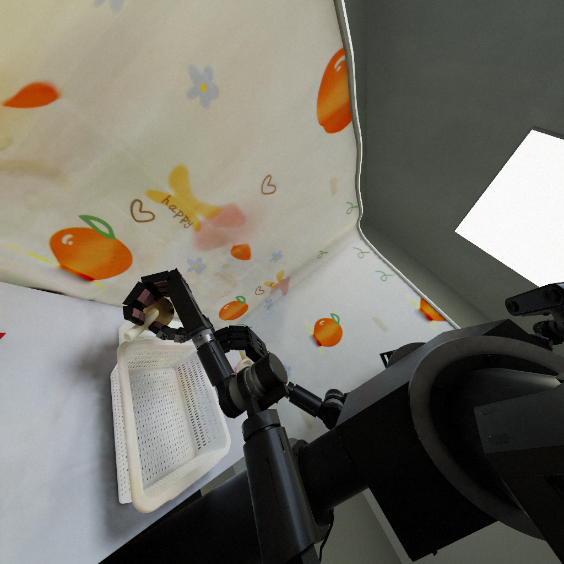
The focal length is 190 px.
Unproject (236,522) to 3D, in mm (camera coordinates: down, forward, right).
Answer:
(527, 417, -101)

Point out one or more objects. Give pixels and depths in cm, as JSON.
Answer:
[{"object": "white basket", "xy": [148, 501], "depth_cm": 33.9}]

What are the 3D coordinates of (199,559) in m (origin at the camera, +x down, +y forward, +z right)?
(0.611, 0.419, -0.182)

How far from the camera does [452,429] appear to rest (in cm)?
25.6

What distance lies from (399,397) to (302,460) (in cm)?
29.2

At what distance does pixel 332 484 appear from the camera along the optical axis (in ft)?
1.290

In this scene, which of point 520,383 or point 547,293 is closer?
point 520,383

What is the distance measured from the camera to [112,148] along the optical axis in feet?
1.294

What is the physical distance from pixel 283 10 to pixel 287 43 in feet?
0.136

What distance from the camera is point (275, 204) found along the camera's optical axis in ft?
2.091

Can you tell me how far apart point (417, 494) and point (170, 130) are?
2.599 ft

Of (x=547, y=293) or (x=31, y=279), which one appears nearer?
(x=547, y=293)

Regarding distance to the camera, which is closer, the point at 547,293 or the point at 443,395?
the point at 443,395

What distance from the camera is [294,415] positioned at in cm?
103.1

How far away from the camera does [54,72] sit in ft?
0.863

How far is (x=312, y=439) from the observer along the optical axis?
0.970 metres

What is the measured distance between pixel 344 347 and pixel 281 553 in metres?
0.882

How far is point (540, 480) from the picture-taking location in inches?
2.78
